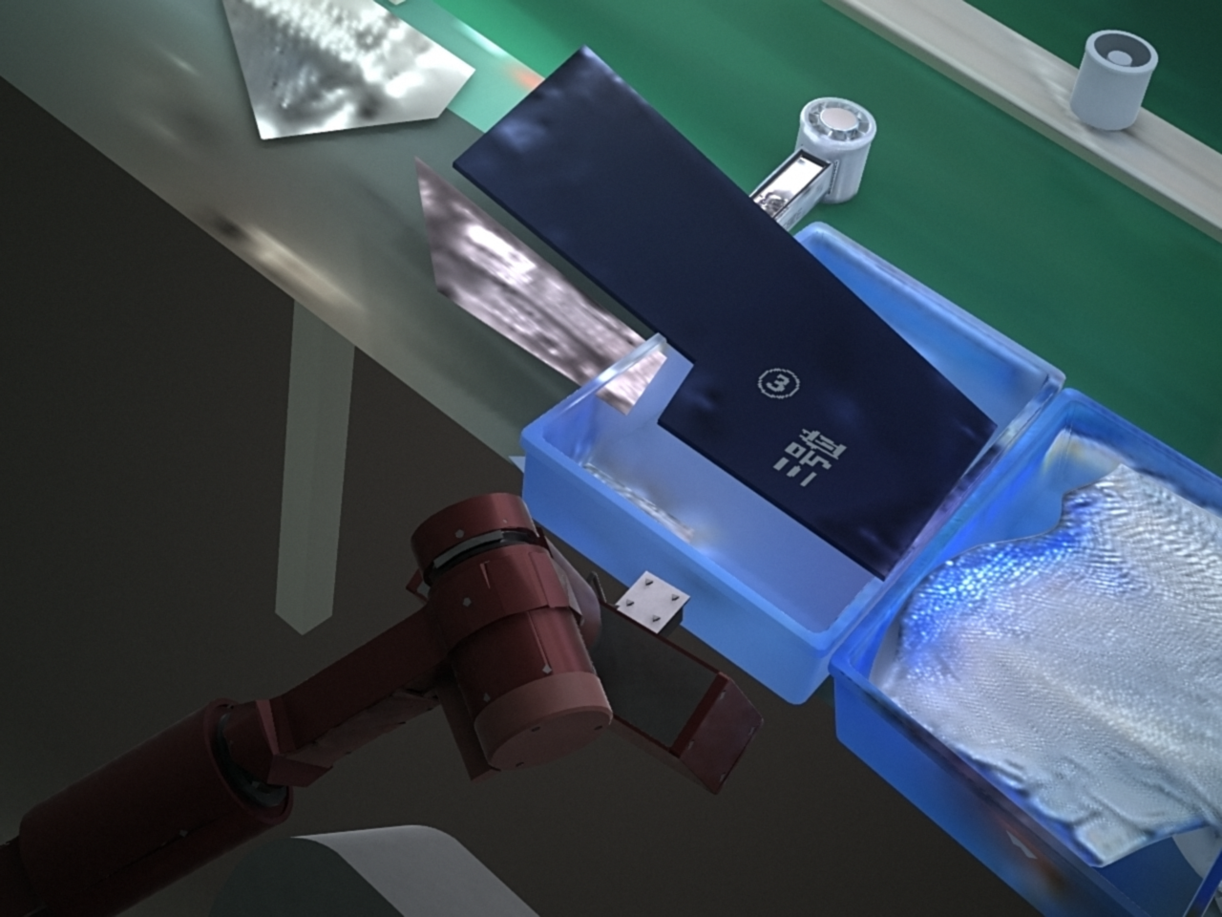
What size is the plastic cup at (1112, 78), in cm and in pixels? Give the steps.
Physical size ≈ 7.6 cm
Endpoints: (1096, 127), (1128, 32)
Size in pixels = √((1128 − 1096)² + (127 − 32)²) = 100 px
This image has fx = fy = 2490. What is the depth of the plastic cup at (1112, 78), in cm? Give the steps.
Distance = focal length × physical size ÷ size in pixels = 2490 × 7.6 ÷ 100 = 189.2 cm
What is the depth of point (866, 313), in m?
1.613
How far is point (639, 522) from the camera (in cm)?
145.7
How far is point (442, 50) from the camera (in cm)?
185.8
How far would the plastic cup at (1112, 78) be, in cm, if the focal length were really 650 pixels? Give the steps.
Distance = focal length × physical size ÷ size in pixels = 650 × 7.6 ÷ 100 = 49.4 cm
